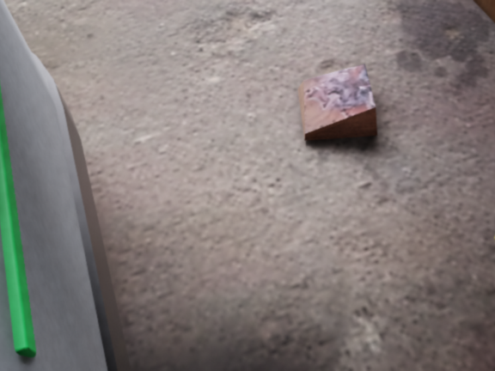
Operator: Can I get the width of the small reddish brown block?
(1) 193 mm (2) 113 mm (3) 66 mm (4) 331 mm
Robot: 3
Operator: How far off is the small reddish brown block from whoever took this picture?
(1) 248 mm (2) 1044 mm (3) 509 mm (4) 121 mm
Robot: 3
